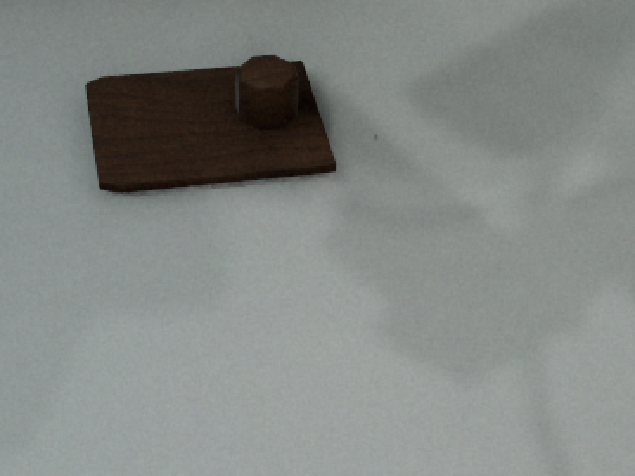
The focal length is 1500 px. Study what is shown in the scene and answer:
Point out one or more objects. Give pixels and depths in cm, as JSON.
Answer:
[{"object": "brown rectangular plate", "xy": [227, 127], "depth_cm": 33.3}]

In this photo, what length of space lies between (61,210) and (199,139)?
0.114 ft

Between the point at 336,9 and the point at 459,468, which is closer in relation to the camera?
the point at 459,468

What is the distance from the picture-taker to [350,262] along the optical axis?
12.05 inches

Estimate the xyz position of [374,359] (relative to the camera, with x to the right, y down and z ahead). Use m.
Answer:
(0.011, 0.023, 0.286)

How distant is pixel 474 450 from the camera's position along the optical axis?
0.884ft

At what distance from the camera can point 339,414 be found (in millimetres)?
275

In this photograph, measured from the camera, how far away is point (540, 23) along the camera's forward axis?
1.232ft

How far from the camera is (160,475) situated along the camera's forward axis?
0.263 metres

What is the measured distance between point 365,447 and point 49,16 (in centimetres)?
15.5

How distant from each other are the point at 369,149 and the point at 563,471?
0.097 meters

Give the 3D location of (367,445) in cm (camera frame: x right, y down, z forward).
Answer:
(0.9, 3.7, 27.0)

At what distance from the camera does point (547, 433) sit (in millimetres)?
273

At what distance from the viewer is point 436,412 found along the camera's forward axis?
27.6cm

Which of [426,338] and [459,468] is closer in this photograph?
[459,468]

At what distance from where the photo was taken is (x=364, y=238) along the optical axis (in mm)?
312

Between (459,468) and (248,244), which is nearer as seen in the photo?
(459,468)
